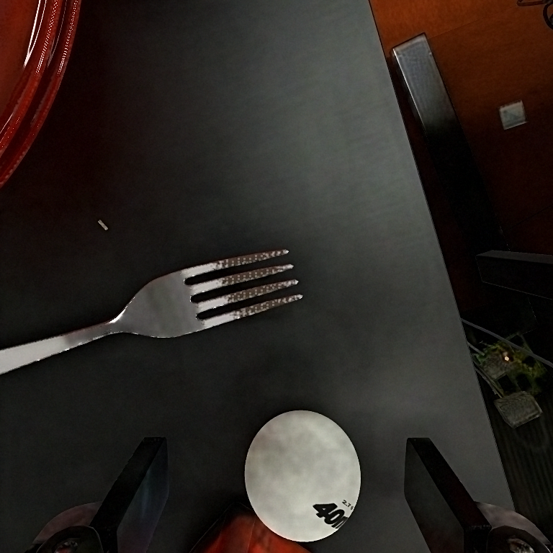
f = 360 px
In the real world, how wide is the white ball? In millimetres, please. Answer: ~38 millimeters
Identify the one closer to the camera: the silver utensil or the white ball. Answer: The white ball
What is the direct line distance between the silver utensil at 168,304 and the white ball at 312,453? In millimetres, please. Answer: ~74 millimeters
